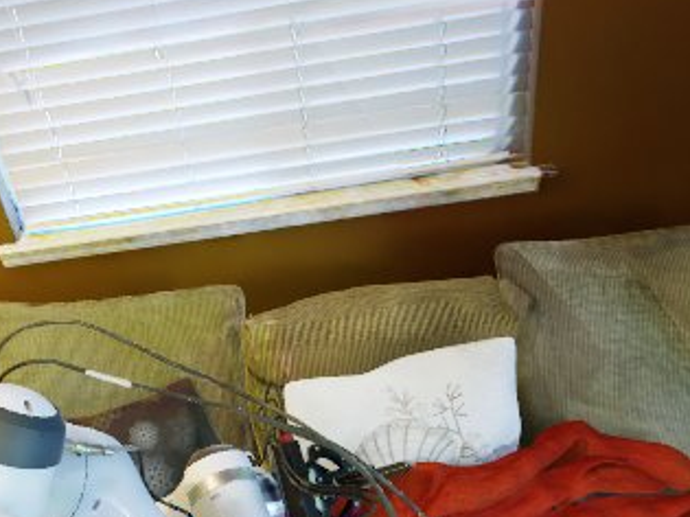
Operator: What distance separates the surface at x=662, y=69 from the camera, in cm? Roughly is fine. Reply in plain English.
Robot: From where the picture was taken, the surface at x=662, y=69 is about 151 centimetres away.
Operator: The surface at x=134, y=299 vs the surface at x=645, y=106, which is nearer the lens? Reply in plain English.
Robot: For the surface at x=134, y=299 versus the surface at x=645, y=106, closer to the camera is the surface at x=134, y=299.
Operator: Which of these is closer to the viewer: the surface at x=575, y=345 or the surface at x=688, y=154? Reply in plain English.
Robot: Of the surface at x=575, y=345 and the surface at x=688, y=154, nearest the camera position is the surface at x=575, y=345.
